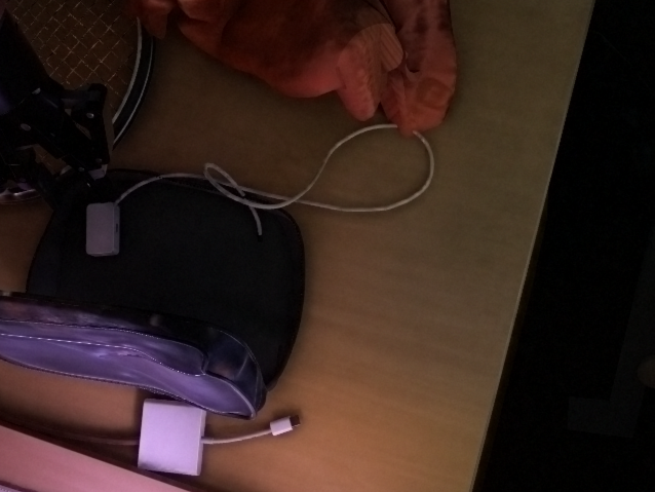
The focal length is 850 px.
Relative to the camera, the small white charger at (95, 215) sits at a depth of 714 millimetres.
Between the red orange cloth at (378, 9) and the surface at (641, 421), the one lying at greater depth is the surface at (641, 421).
The 3D distance between the red orange cloth at (378, 9) and the surface at (570, 431) comes to 925 millimetres.
Of the surface at (321, 297) and the surface at (640, 463), the shallower in depth is the surface at (321, 297).
The nearer to the camera, of the surface at (570, 431) and the surface at (432, 442), is the surface at (432, 442).
Looking through the camera, the surface at (634, 259) is about 1356 millimetres away.
